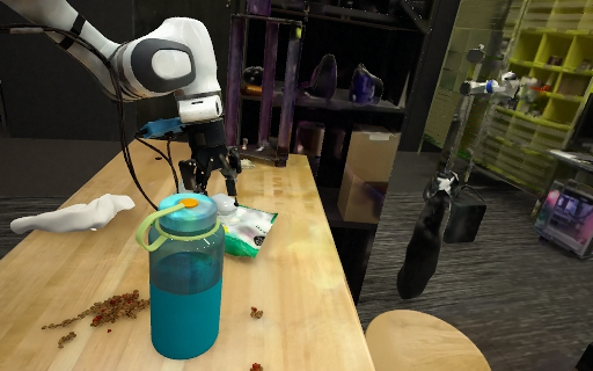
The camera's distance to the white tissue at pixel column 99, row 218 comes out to 69.7 centimeters.
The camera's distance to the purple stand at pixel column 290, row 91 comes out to 108.3 centimeters.
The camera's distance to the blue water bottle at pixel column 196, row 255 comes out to 41.4 centimeters.
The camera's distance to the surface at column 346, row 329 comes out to 56.9 centimeters.
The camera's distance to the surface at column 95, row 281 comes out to 59.1 centimeters.
